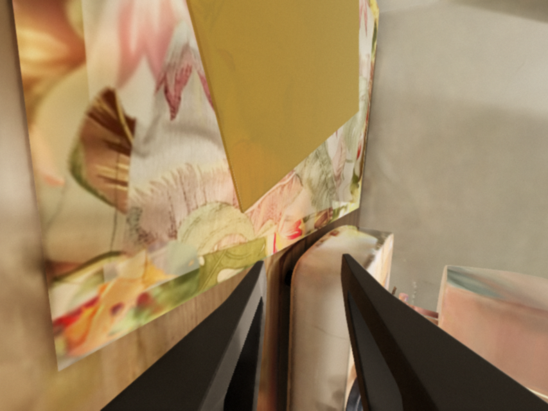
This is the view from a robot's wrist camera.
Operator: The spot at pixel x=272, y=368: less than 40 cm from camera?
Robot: Yes.
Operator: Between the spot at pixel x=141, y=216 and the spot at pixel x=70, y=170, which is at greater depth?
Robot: The spot at pixel x=141, y=216.
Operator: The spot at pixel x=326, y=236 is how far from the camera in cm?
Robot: 30.1 cm.
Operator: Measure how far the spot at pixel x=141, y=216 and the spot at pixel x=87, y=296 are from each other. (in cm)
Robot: 3.9 cm.
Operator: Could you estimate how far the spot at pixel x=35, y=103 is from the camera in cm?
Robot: 9.4 cm.
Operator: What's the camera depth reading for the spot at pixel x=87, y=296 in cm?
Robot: 11.6 cm.
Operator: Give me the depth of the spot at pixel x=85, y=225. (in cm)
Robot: 11.2 cm.
